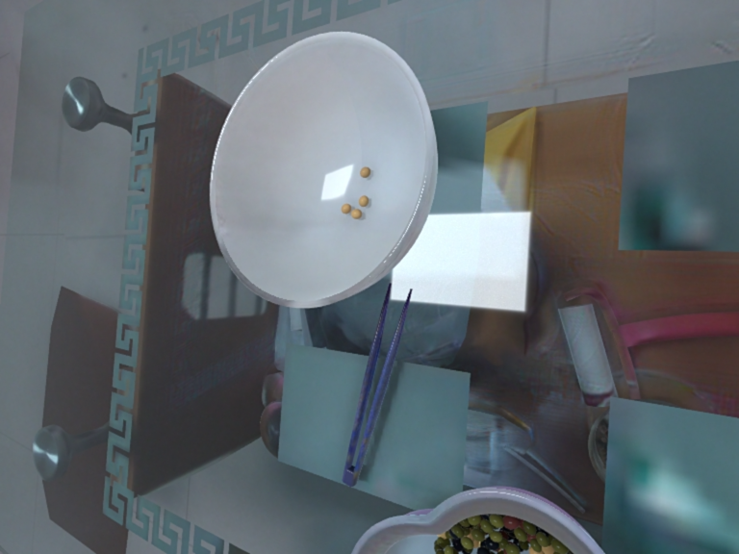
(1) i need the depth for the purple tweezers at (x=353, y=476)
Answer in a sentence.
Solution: That's 7.9 inches.
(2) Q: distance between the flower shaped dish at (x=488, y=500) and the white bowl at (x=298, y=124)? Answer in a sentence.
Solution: They're about 8.1 inches apart.
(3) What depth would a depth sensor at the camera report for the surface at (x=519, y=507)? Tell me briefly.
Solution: 5.6 inches or so.
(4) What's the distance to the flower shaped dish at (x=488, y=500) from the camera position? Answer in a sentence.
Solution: It's roughly 5.8 inches from the lens.
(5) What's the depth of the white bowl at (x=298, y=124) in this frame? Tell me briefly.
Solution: 7.9 inches.
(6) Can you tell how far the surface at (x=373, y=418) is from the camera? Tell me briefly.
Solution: 7.7 inches.
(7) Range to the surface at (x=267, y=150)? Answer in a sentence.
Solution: The depth is 8.0 inches.
